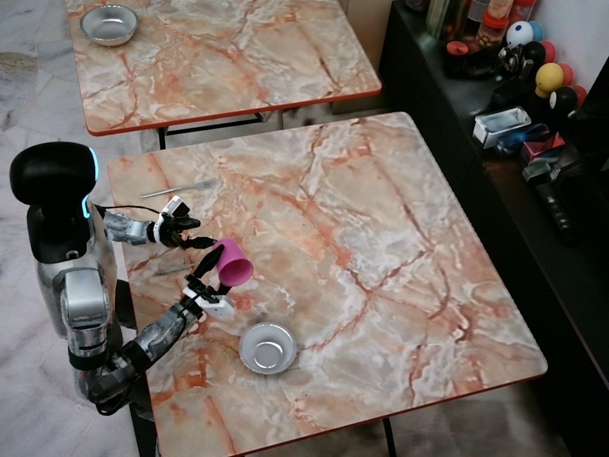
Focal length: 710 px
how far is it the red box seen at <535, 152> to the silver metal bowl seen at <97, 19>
approx. 143cm

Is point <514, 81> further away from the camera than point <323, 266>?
yes

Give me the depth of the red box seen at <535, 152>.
approx. 219cm

